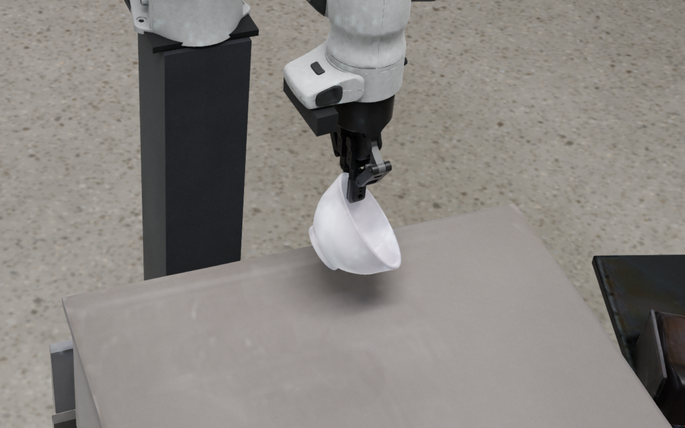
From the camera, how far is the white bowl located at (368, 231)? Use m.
Approximately 1.50 m

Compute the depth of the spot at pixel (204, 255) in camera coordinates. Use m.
Approximately 2.16 m

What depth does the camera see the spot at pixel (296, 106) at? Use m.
Approximately 1.37 m

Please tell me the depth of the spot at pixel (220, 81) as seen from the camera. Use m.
Approximately 1.91 m

